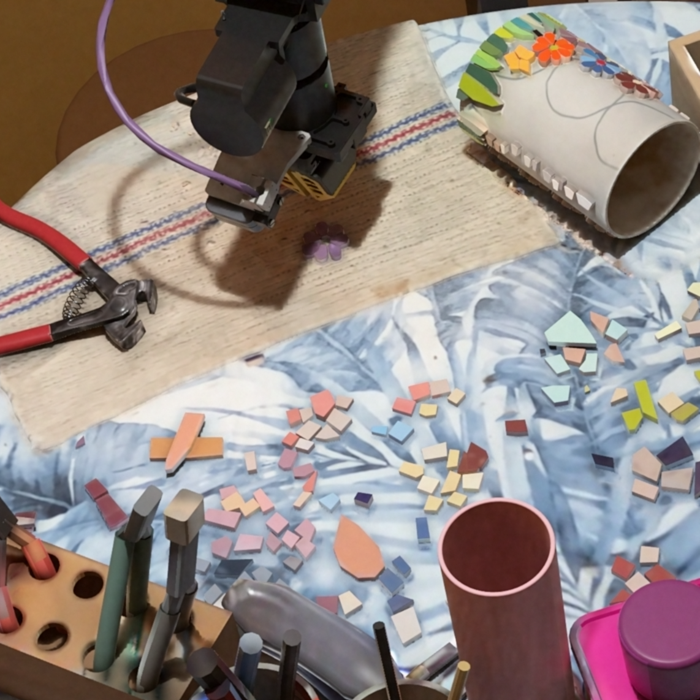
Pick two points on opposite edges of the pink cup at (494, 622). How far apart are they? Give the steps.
Real size ~ 7.2 cm
Edges: (453, 628), (565, 613)
Size in the image = sqrt((565 - 453)**2 + (628 - 613)**2) = 113 px
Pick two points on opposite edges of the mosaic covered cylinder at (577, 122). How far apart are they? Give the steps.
Real size ~ 19.0 cm
Edges: (476, 50), (680, 197)
Size in the image = sqrt((680 - 476)**2 + (197 - 50)**2) = 251 px
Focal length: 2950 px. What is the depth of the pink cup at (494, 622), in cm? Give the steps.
Distance = focal length * real size / size in the image = 2950 * 7.2 / 113 = 188.0 cm
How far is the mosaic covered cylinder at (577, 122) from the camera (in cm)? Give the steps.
Distance = focal length * real size / size in the image = 2950 * 19.0 / 251 = 223.3 cm
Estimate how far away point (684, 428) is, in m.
2.11
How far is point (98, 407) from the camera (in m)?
2.19
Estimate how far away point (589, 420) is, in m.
2.12
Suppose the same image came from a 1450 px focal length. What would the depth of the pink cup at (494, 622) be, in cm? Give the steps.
Distance = focal length * real size / size in the image = 1450 * 7.2 / 113 = 92.4 cm
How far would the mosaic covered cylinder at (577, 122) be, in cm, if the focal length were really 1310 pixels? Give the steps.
Distance = focal length * real size / size in the image = 1310 * 19.0 / 251 = 99.2 cm
